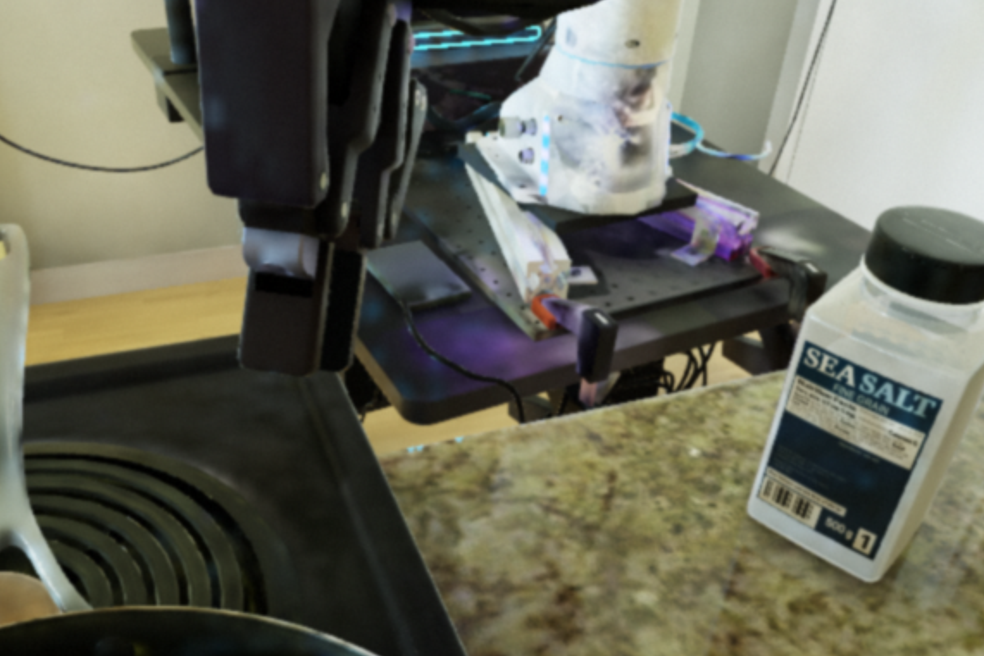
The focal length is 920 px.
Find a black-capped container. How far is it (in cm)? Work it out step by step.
Location: (867, 350)
Opposite edges: (787, 370), (956, 449)
Apparent size = √((956 − 787)² + (449 − 370)²) = 187 px
Actual size ≈ 8.4 cm
Depth = focal length × actual size / apparent size = 920 × 8.4 / 187 = 41.3 cm
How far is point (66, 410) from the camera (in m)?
0.449
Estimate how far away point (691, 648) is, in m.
0.415
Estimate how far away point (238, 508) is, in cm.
39.8
